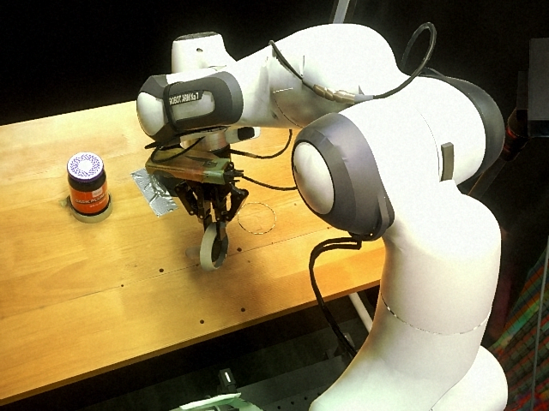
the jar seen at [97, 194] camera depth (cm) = 122.9
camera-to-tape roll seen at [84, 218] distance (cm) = 126.8
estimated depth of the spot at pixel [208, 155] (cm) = 101.4
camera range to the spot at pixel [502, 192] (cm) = 140.5
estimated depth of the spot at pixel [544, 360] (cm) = 173.3
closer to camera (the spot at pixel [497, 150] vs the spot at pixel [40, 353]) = spot at pixel [497, 150]
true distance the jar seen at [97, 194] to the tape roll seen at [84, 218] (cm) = 7.0
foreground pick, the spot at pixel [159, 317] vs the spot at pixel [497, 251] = spot at pixel [497, 251]
